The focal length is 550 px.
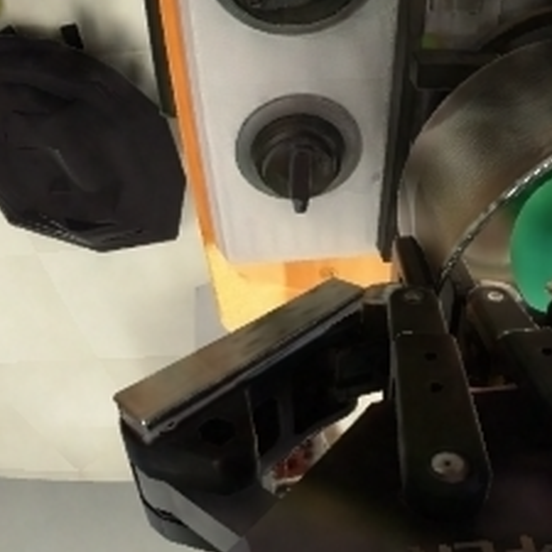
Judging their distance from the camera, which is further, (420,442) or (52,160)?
(52,160)

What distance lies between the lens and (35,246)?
3.485 ft

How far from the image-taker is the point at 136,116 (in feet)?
2.428

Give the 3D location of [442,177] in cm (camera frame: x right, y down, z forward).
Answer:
(4.6, -2.7, 14.2)

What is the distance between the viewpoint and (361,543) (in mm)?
65

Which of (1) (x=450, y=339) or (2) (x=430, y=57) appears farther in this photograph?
(2) (x=430, y=57)

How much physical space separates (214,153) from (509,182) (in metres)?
0.124

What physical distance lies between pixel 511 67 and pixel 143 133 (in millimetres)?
696

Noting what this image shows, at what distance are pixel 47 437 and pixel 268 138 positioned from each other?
1863 millimetres

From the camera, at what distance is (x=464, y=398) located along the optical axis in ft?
0.266

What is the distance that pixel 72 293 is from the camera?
117.5 cm

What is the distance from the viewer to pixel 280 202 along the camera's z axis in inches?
9.07

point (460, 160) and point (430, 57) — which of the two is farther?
point (430, 57)

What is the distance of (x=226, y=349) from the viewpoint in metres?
0.097

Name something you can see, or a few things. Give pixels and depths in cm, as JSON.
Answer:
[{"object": "black bag", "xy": [69, 123], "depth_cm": 70.3}]

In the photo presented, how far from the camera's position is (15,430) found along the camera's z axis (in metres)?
1.720

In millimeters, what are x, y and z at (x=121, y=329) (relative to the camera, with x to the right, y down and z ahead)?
(-373, 133, 1282)
